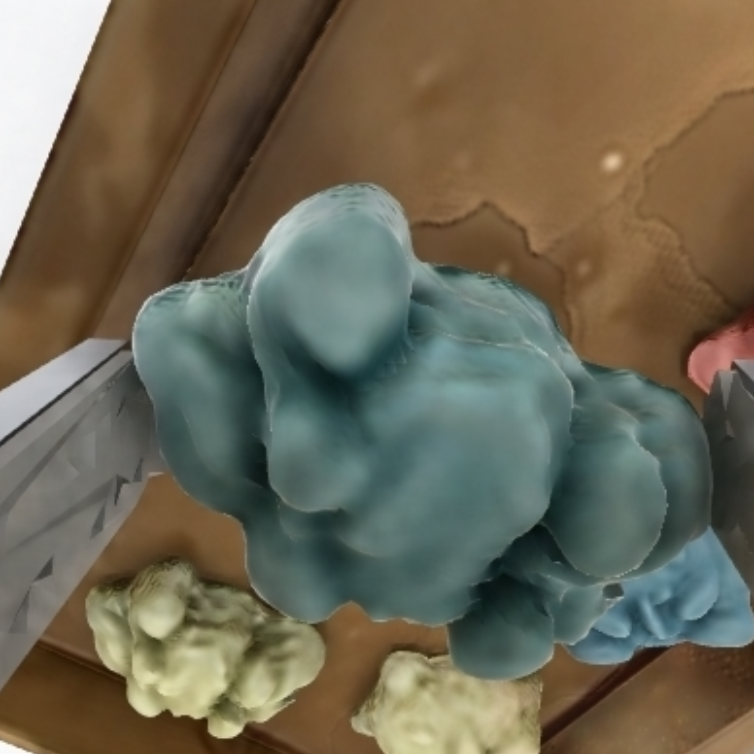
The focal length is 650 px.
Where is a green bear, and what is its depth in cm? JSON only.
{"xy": [210, 634], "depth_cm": 15.4}
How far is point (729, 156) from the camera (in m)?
0.12
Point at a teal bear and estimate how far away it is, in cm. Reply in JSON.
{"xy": [492, 445], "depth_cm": 5.0}
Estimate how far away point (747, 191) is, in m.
0.12
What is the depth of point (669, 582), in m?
0.14
